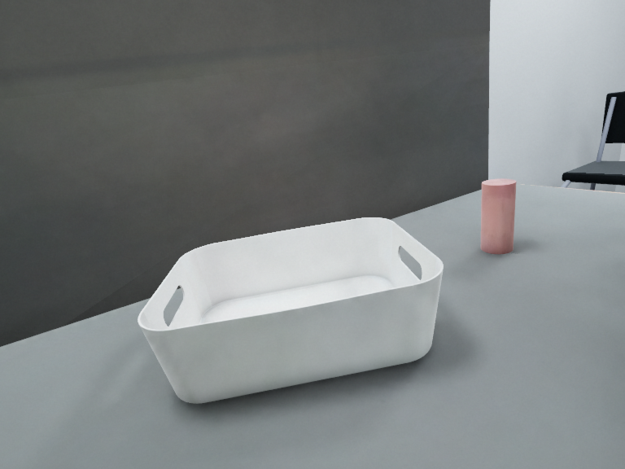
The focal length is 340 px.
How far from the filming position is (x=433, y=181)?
823 mm

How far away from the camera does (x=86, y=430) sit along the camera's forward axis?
296 millimetres

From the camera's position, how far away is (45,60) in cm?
44.6

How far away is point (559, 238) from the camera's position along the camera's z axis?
52.3cm

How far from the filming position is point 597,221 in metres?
0.56

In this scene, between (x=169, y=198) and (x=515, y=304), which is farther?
(x=169, y=198)

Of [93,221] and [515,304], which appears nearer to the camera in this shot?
[515,304]

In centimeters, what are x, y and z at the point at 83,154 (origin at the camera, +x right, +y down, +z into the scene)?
(-33.0, -11.5, 48.5)

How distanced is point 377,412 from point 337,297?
0.612 ft

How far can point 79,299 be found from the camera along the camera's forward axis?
1.695ft

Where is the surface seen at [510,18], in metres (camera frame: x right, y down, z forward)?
(1.109, -1.209, 1.883)

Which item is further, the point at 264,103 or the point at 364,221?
the point at 264,103

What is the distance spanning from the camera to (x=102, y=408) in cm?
31.9

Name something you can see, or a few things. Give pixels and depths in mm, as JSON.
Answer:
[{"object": "pink cylinder", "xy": [491, 234], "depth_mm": 495}, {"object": "white box", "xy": [252, 292], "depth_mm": 482}]

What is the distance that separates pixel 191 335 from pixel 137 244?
1.089 ft

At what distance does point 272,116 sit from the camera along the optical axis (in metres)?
0.60

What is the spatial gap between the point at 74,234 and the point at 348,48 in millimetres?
572

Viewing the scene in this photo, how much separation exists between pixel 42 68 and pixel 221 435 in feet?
1.66
